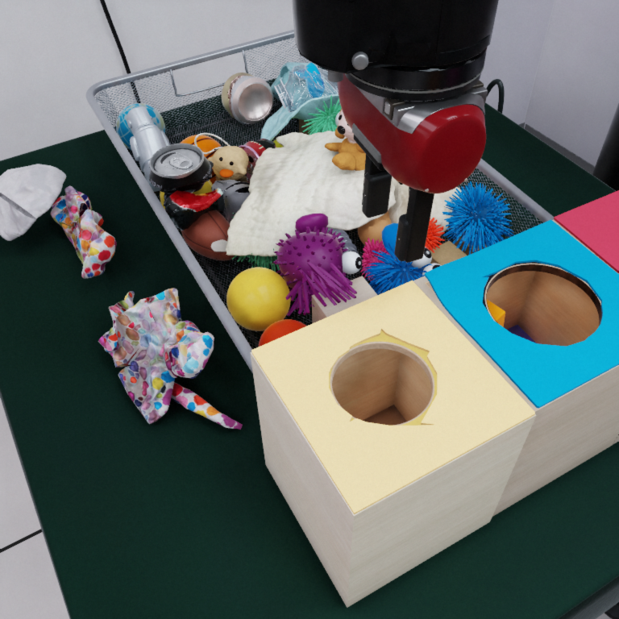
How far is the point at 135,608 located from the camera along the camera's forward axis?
46.5 centimetres

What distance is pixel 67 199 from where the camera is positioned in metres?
0.695

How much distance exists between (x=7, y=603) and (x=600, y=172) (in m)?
1.233

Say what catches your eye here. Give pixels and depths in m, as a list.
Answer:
- mesh bin (218, 304): 0.552 m
- wooden box (427, 450): 0.375 m

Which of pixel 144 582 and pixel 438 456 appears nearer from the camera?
pixel 438 456

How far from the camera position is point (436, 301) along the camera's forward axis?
0.454 meters

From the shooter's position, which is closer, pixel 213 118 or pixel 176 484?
pixel 176 484

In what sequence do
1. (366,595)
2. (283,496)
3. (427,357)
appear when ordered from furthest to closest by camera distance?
(283,496), (366,595), (427,357)

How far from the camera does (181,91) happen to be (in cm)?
134.2

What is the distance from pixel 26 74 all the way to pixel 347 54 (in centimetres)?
104.2

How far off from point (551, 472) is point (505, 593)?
97mm

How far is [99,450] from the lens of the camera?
551 mm

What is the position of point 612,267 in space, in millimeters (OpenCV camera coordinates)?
(217, -30, 471)

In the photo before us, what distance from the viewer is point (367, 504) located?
354 mm

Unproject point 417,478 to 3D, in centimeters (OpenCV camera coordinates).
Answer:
(5.9, 9.3, 36.3)

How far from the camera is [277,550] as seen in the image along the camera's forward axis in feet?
1.612

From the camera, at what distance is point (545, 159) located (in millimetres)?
810

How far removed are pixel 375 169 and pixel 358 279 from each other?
176mm
